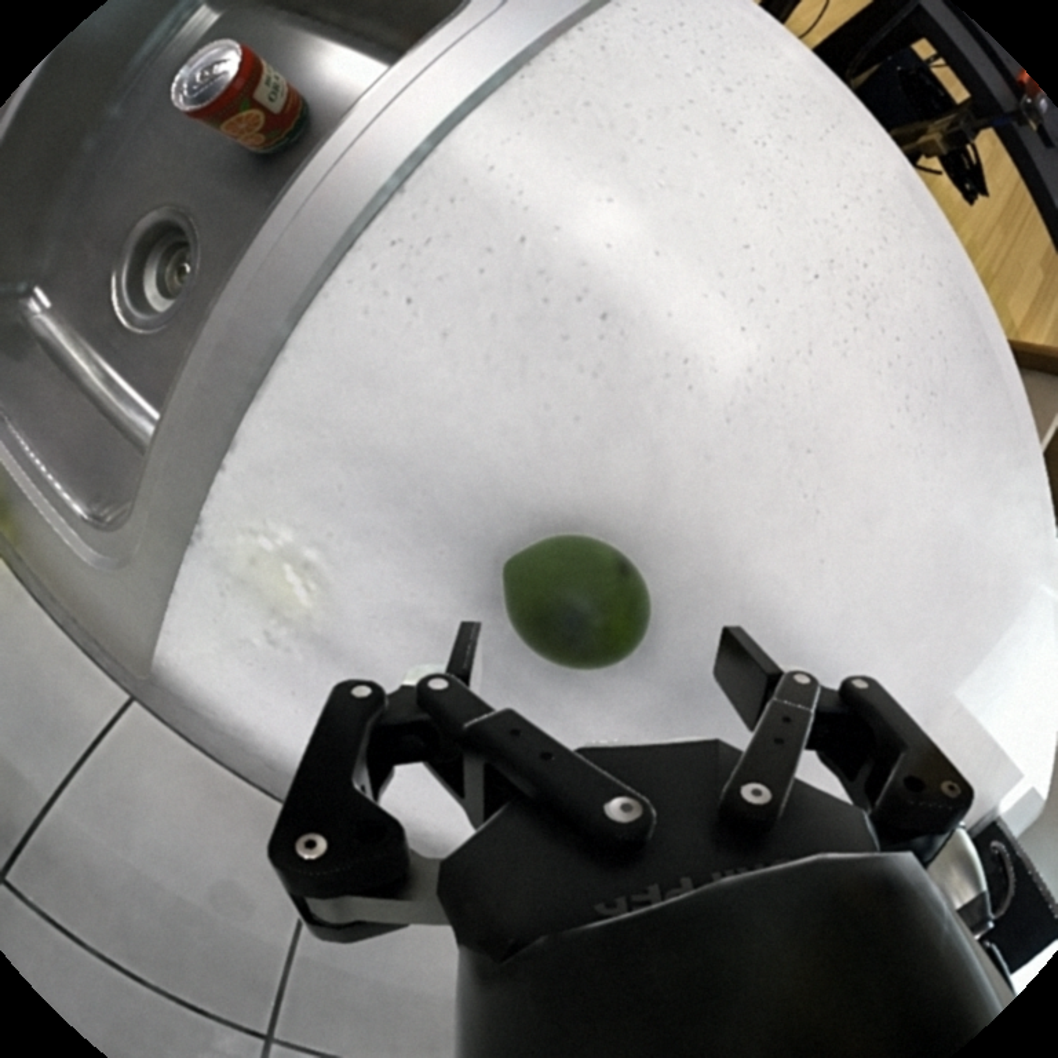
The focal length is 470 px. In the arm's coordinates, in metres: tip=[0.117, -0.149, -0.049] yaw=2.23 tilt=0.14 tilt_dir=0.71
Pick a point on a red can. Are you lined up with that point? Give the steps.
Red can: pixel (222, 101)
Where the gripper would land: (598, 628)
Error right in the image ≈ -0.218 m
Error up in the image ≈ 0.269 m
Image right, in the arm's axes = (cos(yaw), sin(yaw)) = (cos(2.23), sin(2.23)) = (-0.612, 0.790)
Image up, in the arm's axes = (-sin(yaw), cos(yaw)) = (-0.790, -0.612)
Move = error right * image right + error up * image up = -0.218 * (-0.612, 0.790) + 0.269 * (-0.790, -0.612) = (-0.079, -0.337) m
Target = tip + move = (0.117, -0.149) + (-0.079, -0.337) = (0.038, -0.486) m
Length of the move = sqrt((-0.079)^2 + (-0.337)^2) = 0.346 m
Lined up (within 0.02 m)? 0.346 >= 0.02, so no
